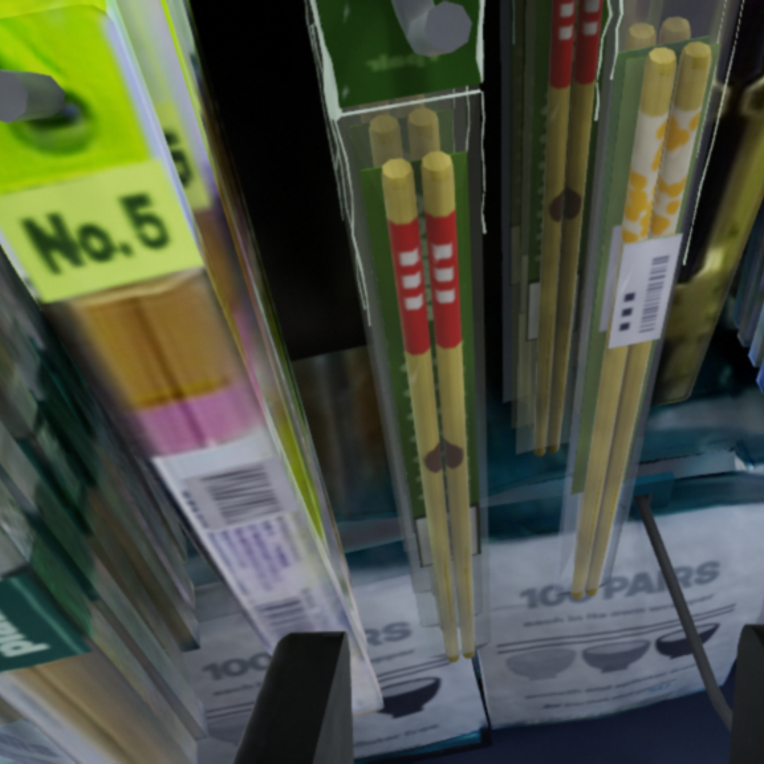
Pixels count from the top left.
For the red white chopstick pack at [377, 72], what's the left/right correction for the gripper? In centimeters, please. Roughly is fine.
2 centimeters to the left
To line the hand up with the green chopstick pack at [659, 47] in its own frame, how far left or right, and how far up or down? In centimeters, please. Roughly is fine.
3 centimeters to the right and 7 centimeters up
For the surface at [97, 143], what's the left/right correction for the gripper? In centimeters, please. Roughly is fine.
5 centimeters to the left
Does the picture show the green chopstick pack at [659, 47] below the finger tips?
no
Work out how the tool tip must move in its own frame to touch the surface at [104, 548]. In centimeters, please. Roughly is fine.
10 centimeters to the left, 5 centimeters down and 15 centimeters forward
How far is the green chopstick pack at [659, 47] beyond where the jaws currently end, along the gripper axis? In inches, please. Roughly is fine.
4 inches
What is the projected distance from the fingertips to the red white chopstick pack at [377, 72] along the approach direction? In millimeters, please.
72 millimeters
